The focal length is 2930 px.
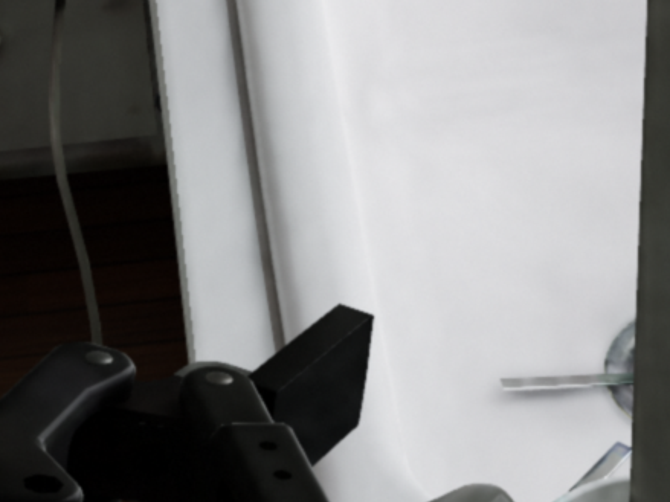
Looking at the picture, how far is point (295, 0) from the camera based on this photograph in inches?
60.58

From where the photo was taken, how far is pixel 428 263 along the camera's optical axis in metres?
1.69

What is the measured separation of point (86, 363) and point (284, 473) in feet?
0.16

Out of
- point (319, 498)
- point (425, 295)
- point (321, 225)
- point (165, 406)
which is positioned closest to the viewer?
point (319, 498)

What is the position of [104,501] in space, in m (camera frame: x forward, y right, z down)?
(0.468, -0.037, 0.040)

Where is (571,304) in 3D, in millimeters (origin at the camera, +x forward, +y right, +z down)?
(1659, 134, 30)

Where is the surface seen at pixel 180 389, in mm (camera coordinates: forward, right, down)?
(463, -24, 22)

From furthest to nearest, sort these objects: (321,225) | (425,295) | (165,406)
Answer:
(425,295), (321,225), (165,406)

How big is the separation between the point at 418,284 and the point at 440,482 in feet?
0.52

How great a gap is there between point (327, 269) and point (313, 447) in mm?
896

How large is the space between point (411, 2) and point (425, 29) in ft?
0.07

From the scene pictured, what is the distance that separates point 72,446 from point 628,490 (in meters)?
0.66

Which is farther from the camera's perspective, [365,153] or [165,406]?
[365,153]

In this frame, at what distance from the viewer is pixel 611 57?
5.802 ft

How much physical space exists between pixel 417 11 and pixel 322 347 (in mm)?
1267

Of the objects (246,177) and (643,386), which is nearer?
(643,386)

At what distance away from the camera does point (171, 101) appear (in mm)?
1511

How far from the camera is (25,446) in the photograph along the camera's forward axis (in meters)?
0.43

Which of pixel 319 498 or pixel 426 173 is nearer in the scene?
pixel 319 498

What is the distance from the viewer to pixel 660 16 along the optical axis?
0.40m

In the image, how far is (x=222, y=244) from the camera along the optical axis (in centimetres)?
142.8

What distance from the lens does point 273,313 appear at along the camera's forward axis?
139.0cm

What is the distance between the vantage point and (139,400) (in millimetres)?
465
